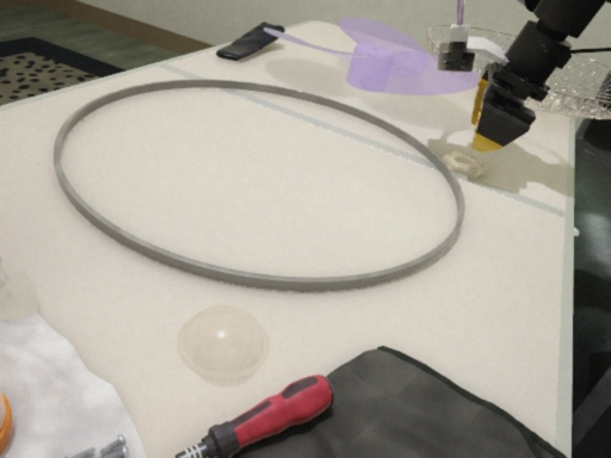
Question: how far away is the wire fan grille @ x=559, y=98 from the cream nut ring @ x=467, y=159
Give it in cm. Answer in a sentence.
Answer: The cream nut ring @ x=467, y=159 and the wire fan grille @ x=559, y=98 sit about 46.4 cm from each other.

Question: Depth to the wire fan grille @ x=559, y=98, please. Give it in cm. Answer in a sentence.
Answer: From the lens, the wire fan grille @ x=559, y=98 is about 100.7 cm away.

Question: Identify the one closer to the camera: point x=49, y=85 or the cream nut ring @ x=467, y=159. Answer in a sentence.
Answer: Of the two, point x=49, y=85 and the cream nut ring @ x=467, y=159, the one nearest the camera is the cream nut ring @ x=467, y=159.

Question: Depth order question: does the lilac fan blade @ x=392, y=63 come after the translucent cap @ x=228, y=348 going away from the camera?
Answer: yes

